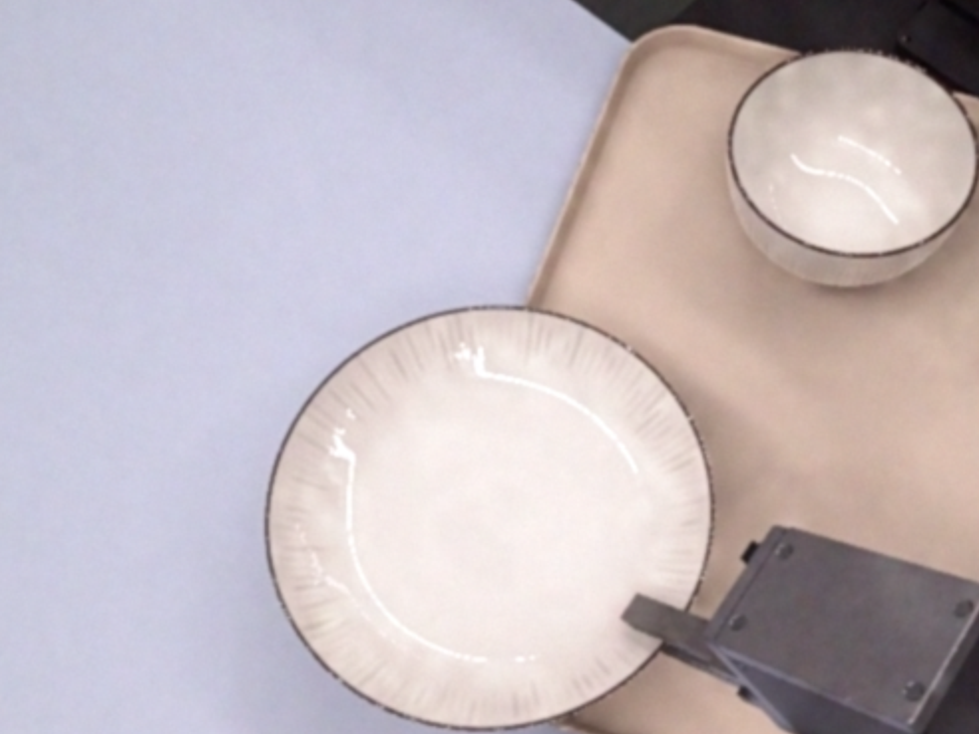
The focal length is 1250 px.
width of the white plate (centimeters)? -> 18.1
what is distance of the white bowl to the camera
[centimeters] -> 62.9
